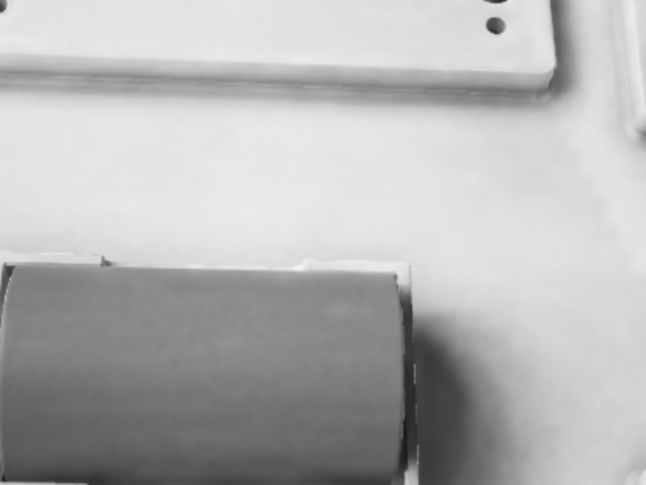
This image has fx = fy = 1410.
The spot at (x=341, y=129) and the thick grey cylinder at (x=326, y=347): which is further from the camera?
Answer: the spot at (x=341, y=129)
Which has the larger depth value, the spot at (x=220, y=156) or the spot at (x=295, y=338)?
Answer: the spot at (x=220, y=156)
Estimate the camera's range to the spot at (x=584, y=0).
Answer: 273mm
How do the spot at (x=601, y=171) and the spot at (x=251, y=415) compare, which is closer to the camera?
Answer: the spot at (x=251, y=415)
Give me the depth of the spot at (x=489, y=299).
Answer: 245mm
